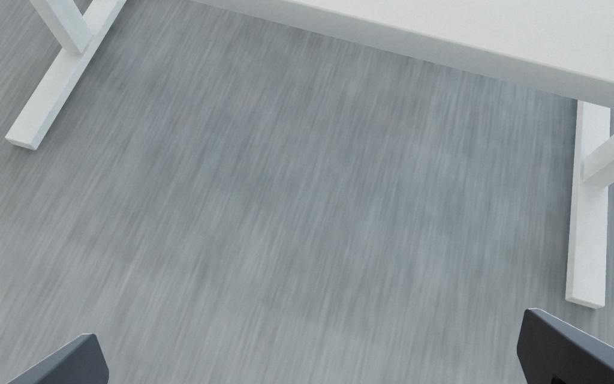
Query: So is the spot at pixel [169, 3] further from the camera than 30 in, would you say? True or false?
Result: True
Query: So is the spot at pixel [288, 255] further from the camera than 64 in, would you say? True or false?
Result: False
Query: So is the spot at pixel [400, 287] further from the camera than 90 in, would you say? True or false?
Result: False
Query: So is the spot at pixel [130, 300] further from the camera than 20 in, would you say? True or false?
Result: True
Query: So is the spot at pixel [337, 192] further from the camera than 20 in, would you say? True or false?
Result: True
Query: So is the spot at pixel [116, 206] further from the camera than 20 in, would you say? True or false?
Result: True
